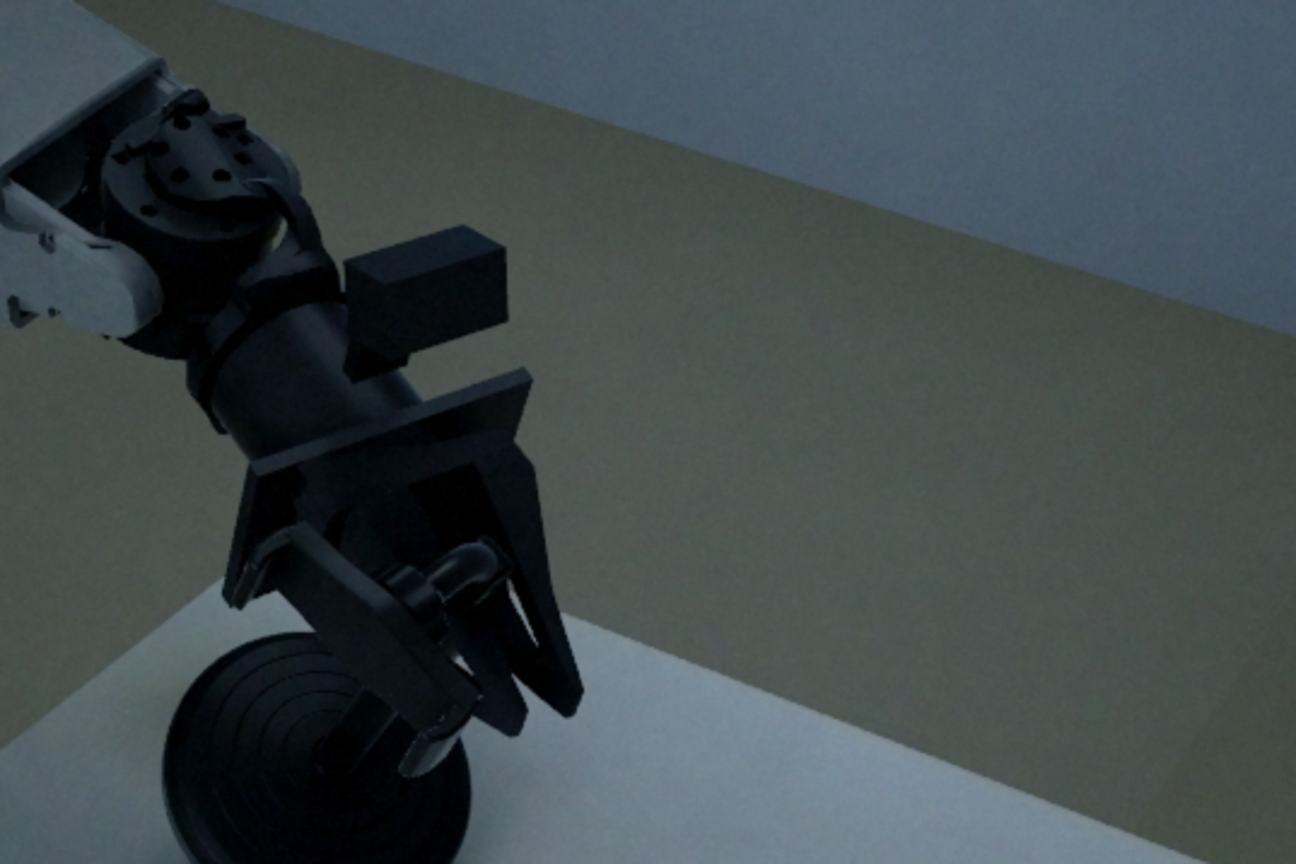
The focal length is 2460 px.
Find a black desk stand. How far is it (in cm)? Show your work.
Pixel: (290, 836)
Opposite edges: (181, 697), (463, 746)
Apparent size = √((463 - 181)² + (746 - 697)²) = 286 px
Actual size ≈ 10.4 cm
Distance from the camera = focal length · actual size / apparent size = 2460 · 10.4 / 286 = 89.5 cm
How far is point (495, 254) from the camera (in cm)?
71.6
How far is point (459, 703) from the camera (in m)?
0.672
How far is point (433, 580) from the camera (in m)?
0.698
